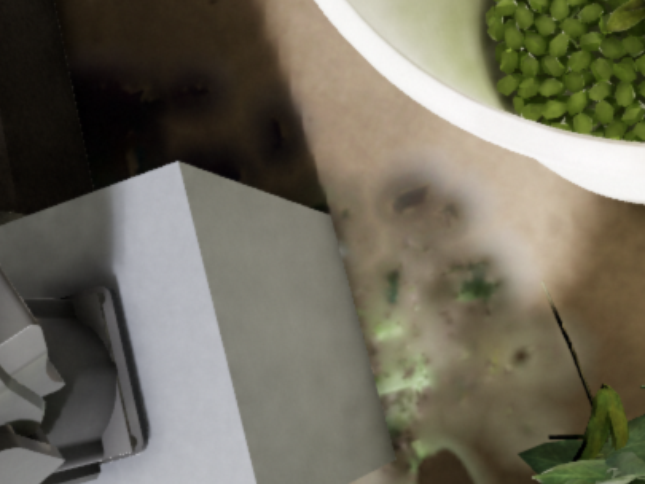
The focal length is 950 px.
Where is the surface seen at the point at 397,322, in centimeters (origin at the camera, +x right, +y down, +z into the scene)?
(4.1, 4.4, 52.7)

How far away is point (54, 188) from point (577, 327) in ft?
0.99

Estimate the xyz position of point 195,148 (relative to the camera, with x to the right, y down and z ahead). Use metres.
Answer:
(-0.077, -0.056, 0.577)

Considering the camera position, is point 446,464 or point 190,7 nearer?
point 446,464

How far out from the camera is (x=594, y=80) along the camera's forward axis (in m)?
0.49

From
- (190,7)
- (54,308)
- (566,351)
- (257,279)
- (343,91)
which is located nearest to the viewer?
(54,308)

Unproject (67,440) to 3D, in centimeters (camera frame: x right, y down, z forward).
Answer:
(-8.9, 6.9, 33.6)

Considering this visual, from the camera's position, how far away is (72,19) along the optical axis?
613 mm

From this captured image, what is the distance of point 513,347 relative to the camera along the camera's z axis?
1.659ft

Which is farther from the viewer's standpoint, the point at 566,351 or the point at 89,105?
the point at 89,105

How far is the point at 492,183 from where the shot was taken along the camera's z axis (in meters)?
0.52

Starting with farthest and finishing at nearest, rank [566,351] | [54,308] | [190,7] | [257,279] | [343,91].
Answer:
[190,7], [343,91], [566,351], [257,279], [54,308]

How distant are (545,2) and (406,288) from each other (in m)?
0.17

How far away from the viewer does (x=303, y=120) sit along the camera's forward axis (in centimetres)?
55.6

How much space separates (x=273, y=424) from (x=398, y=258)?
17.7 cm

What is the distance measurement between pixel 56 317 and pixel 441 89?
17.6cm

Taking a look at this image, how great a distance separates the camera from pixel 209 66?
1.899 feet

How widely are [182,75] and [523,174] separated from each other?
0.712ft

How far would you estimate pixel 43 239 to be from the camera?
384 millimetres

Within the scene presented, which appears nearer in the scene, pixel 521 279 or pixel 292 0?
pixel 521 279

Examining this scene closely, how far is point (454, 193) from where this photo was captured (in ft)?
1.72

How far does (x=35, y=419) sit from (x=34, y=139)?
308mm

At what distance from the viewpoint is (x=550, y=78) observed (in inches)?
19.84
